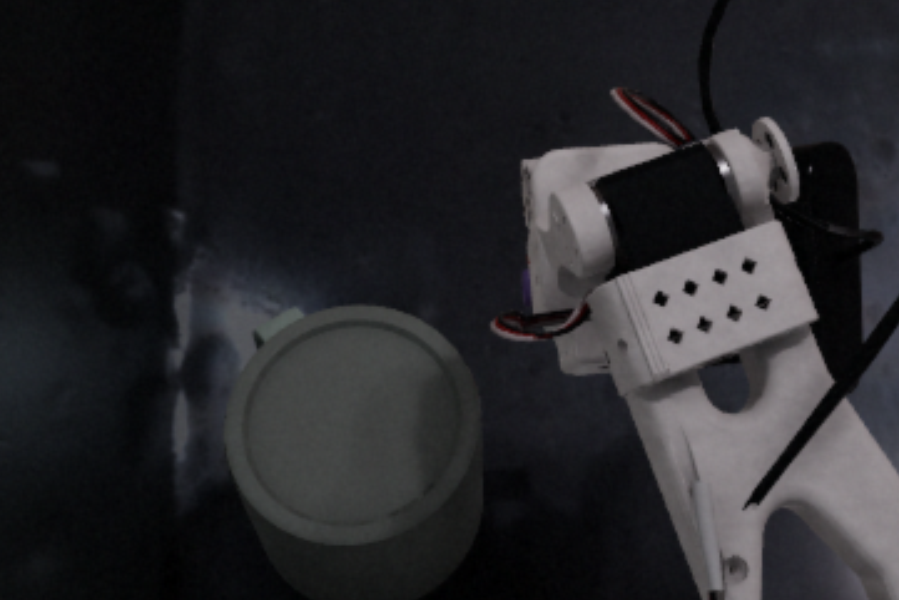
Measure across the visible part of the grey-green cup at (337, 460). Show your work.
Actual span ≈ 8.6 cm
Opposite edges: (227, 460), (482, 460)
Span in pixels = 482 - 227 = 255 px
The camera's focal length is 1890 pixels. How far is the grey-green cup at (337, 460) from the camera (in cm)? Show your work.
Depth = focal length · actual span / span in pixels = 1890 · 8.6 / 255 = 63.7 cm
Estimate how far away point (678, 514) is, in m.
0.48
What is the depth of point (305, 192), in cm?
79.8
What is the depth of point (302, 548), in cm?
63.9
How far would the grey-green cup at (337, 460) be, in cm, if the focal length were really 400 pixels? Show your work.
Depth = focal length · actual span / span in pixels = 400 · 8.6 / 255 = 13.5 cm
